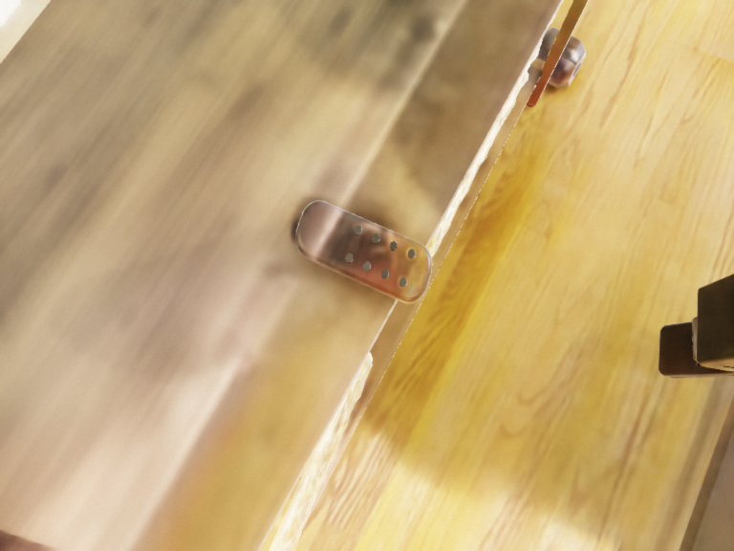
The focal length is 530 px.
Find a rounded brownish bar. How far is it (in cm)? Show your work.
Pixel: (349, 250)
Endpoints: (298, 223), (428, 280)
Size in pixels = √((428 − 298)² + (280 − 223)²) = 142 px
True size ≈ 8.6 cm
Distance from the camera = focal length × true size ÷ size in pixels = 530 × 8.6 ÷ 142 = 32.1 cm
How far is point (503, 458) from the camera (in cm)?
71.2
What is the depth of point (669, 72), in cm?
83.3
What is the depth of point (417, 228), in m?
0.338
